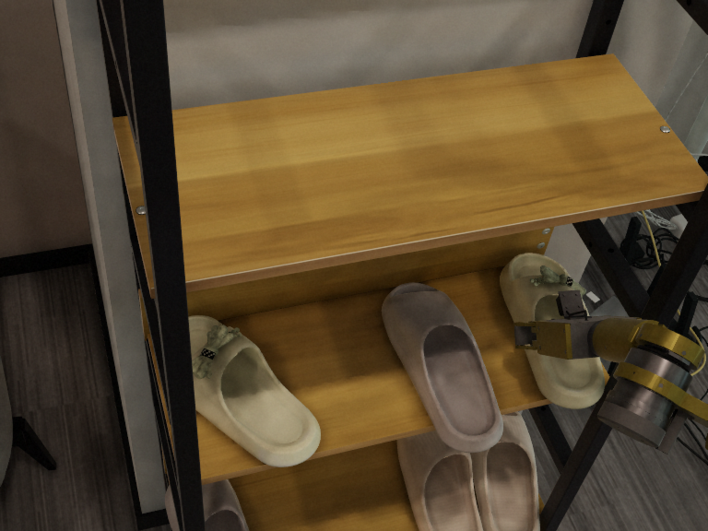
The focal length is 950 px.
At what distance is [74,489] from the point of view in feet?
6.01

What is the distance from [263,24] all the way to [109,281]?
43.0cm

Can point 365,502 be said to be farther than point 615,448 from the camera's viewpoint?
No

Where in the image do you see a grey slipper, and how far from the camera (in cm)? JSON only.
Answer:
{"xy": [467, 400], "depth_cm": 120.8}

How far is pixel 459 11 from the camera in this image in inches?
42.68

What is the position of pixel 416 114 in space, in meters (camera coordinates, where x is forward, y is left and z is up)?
(1.030, -0.068, 0.164)

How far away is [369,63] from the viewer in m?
1.10

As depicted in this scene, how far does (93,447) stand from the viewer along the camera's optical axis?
1896 mm

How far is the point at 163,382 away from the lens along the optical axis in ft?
3.32

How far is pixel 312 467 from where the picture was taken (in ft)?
5.14

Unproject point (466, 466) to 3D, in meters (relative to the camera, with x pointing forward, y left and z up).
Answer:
(1.548, -0.185, -0.329)

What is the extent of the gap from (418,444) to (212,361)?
51.6 cm

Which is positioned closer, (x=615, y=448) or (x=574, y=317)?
(x=574, y=317)

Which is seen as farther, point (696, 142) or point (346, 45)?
point (696, 142)

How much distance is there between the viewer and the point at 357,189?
3.103 ft

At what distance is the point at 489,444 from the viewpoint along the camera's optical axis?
1.17 metres

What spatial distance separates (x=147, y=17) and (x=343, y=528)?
3.540 ft

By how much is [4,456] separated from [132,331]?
0.48 metres
